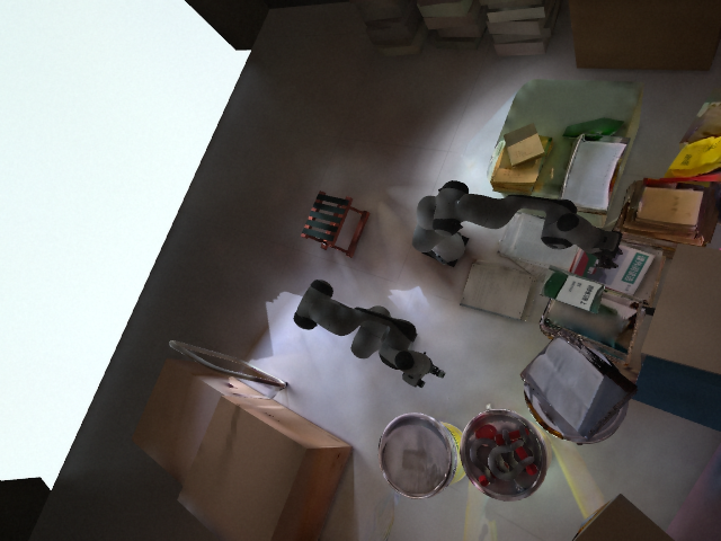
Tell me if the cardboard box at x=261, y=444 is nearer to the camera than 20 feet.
Yes
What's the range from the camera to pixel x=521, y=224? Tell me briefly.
I'd say 7.2 feet.
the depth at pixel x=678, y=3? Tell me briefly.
Roughly 5.7 feet.
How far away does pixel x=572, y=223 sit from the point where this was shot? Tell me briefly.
Somewhere near 4.9 feet.
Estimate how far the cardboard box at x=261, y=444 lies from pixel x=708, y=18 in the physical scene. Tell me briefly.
I get 8.4 feet.
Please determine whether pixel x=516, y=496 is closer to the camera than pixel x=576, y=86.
Yes
